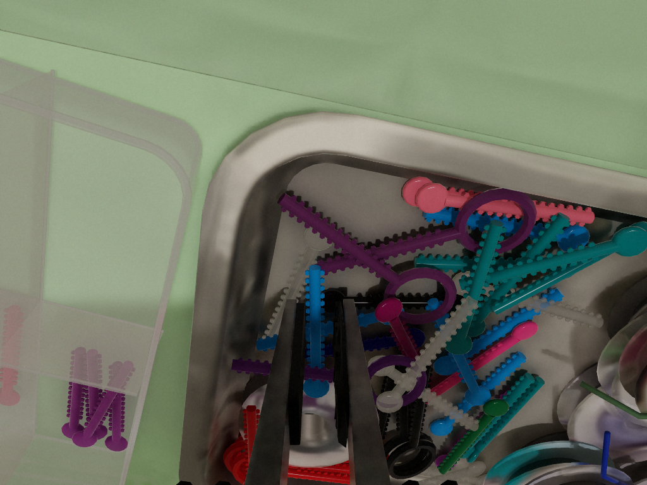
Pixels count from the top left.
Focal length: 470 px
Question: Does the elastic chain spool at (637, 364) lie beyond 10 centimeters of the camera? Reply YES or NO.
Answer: YES.

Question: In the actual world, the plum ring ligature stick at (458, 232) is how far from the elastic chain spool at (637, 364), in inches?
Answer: About 3.3 inches.

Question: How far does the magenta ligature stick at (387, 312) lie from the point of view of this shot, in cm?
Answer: About 17.0 centimeters.

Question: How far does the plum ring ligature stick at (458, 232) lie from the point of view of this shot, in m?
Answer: About 0.160 meters.

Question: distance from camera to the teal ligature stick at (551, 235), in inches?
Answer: About 6.3 inches.

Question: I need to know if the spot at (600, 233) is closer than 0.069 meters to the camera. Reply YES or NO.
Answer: NO.

